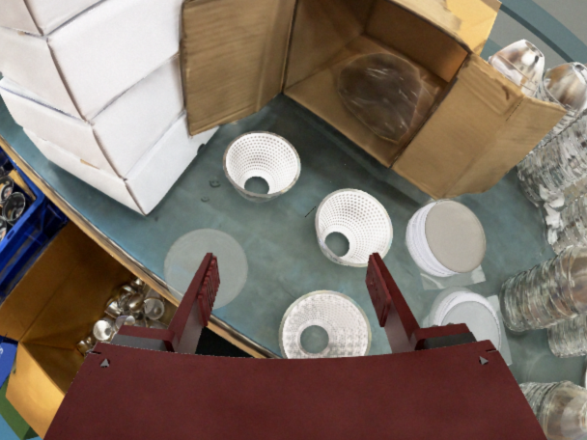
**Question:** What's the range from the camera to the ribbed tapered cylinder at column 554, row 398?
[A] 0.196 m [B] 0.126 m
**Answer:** A

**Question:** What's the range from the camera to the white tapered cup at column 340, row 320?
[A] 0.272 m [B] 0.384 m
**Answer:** A

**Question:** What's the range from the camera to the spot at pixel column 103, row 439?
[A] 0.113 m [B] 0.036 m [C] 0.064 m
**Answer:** C

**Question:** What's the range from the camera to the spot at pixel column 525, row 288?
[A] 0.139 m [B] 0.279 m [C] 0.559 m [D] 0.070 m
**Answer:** B

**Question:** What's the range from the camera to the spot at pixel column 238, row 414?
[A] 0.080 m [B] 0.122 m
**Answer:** A

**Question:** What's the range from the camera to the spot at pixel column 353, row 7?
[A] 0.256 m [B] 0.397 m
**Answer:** B

